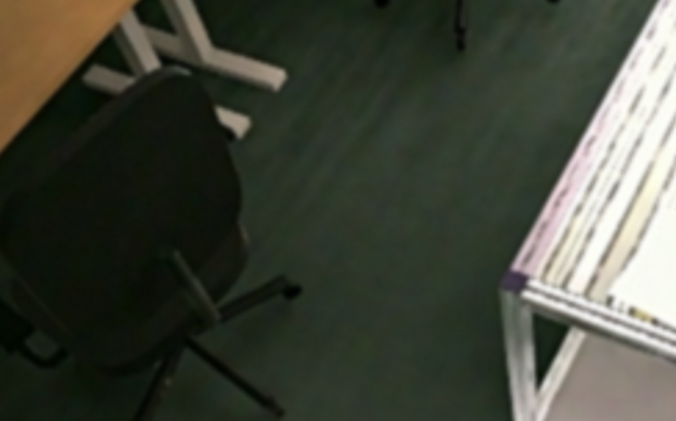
Farther one, pixel [666, 308] or pixel [475, 189]?
pixel [475, 189]
I need to know if pixel [394, 162] is closer than 170 cm to the camera. Write 1 for yes and 0 for no.
0
Pixel [394, 162] from pixel [619, 34], distance? [centimeters]
86 cm
What is the depth value of pixel [344, 134]? [centimeters]
291 cm
What depth does the camera see pixel [525, 92] at? [centimeters]
286 cm
distance from camera to pixel [619, 34]? [centimeters]
293 cm
From where this photo was taken, how far away is pixel [411, 275]? [centimeters]
255 cm
